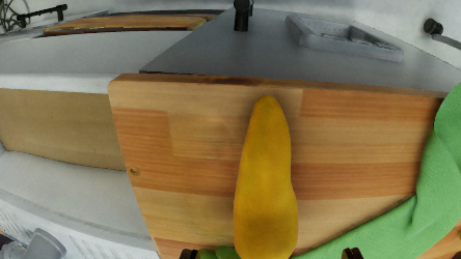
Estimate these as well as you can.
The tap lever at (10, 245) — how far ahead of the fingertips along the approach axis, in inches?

approximately 1.7 in

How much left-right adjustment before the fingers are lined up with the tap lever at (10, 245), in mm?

302 mm to the left

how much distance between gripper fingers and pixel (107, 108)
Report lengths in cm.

approximately 21.2 cm

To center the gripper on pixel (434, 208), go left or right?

right

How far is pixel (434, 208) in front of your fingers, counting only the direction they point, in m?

approximately 0.050 m

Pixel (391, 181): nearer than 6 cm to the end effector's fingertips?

no

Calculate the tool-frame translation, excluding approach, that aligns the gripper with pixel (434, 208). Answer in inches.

5.1 in to the right, 0.8 in down

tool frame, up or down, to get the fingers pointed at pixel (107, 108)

up

